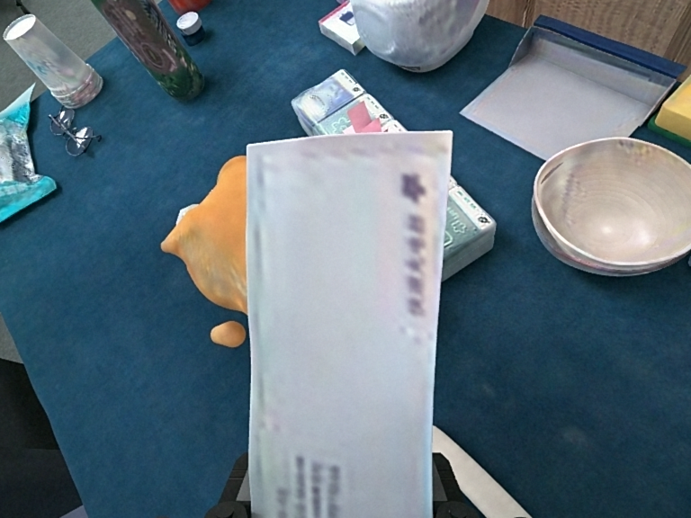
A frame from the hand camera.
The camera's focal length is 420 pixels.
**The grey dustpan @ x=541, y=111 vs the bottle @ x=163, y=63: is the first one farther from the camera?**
No

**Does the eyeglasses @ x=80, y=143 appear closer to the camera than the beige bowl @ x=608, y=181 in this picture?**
No

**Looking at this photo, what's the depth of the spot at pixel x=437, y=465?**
About 15.3 centimetres

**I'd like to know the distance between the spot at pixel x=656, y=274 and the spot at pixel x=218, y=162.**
About 48.5 centimetres

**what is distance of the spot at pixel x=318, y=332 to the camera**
About 11.9 centimetres

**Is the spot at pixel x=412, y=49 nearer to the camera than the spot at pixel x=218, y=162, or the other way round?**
The spot at pixel x=412, y=49

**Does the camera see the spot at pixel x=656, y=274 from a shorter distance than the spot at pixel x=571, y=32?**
Yes

